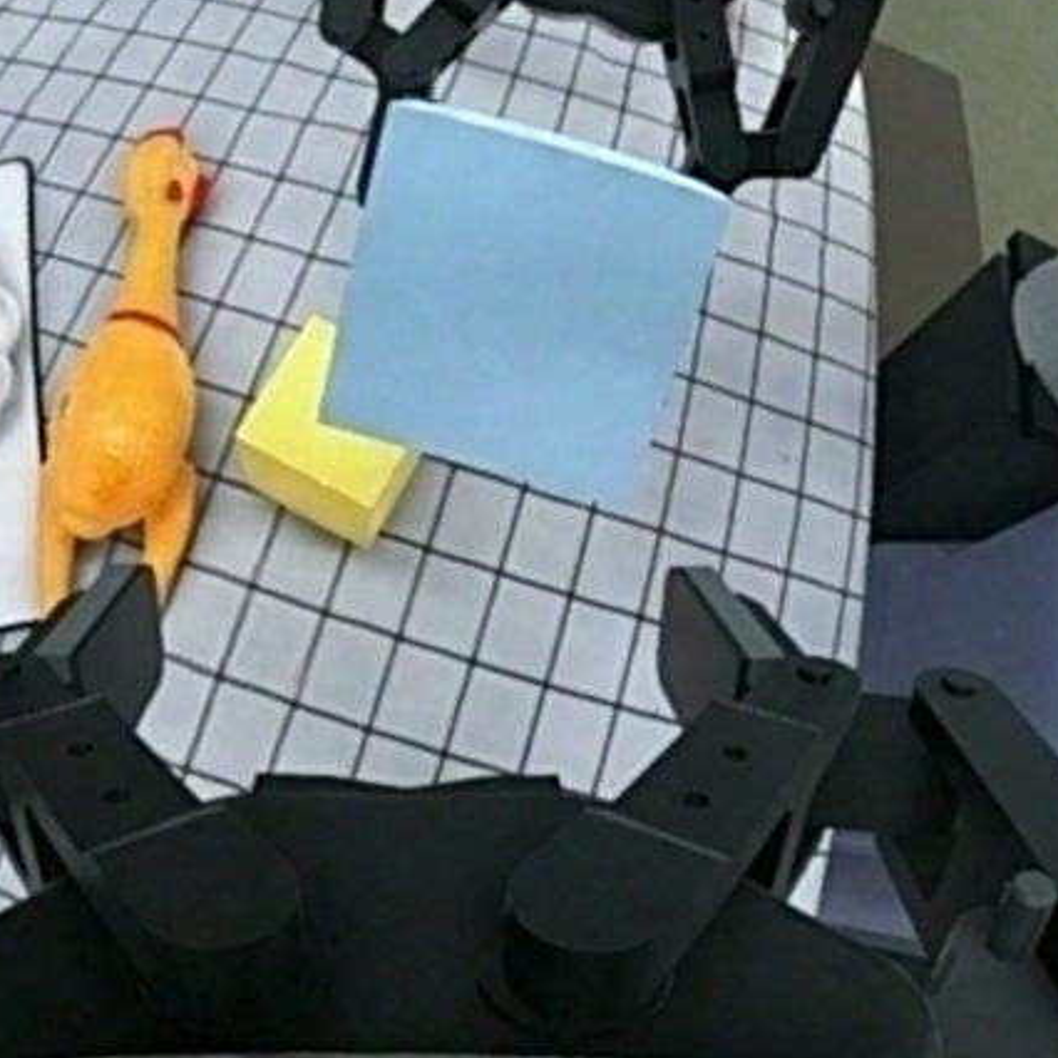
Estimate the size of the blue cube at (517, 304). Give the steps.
Physical size: about 7.2 cm
Edges: (473, 466), (565, 136)
Apparent size = sqrt((565 - 473)^2 + (466 - 136)^2) = 343 px
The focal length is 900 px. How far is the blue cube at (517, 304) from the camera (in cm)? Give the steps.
Distance from the camera = focal length * physical size / apparent size = 900 * 7.2 / 343 = 18.9 cm
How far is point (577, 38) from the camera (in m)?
0.603
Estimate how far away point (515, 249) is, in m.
0.175
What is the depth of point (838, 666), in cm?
10.3
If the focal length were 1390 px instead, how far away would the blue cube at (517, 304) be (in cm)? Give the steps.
Distance from the camera = focal length * physical size / apparent size = 1390 * 7.2 / 343 = 29.2 cm
